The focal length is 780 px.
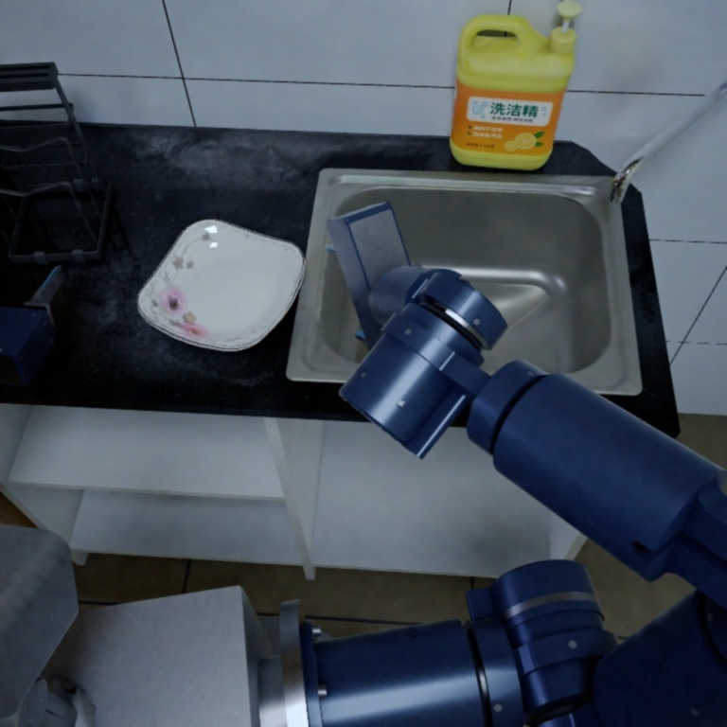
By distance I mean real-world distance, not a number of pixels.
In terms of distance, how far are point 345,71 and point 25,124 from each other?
0.522 m

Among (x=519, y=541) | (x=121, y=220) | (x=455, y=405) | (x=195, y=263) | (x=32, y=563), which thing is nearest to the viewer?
(x=32, y=563)

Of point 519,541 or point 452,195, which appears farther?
point 519,541

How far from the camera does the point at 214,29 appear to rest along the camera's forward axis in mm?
1066

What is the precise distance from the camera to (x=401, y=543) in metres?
1.567

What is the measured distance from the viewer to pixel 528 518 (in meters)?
1.590

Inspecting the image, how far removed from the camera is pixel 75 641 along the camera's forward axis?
58.9 centimetres

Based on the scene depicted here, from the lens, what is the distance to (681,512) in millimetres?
392

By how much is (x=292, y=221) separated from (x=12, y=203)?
1.349ft

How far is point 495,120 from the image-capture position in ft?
3.481

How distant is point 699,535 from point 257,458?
997 mm

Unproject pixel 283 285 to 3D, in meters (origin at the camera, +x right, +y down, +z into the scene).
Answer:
(-0.104, -0.102, 1.018)

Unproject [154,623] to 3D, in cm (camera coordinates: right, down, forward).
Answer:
(-15.9, 19.8, 59.5)

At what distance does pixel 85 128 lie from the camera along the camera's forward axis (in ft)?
4.003

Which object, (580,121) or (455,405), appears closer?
(455,405)

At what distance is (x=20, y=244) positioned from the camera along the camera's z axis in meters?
1.094

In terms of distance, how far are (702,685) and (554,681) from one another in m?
0.171

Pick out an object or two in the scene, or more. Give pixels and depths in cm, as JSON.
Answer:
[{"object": "yellow detergent jug", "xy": [496, 84], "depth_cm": 101.2}, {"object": "white floral plate", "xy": [223, 294], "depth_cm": 101.6}, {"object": "metal dish rack", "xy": [12, 81], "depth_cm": 94.1}]
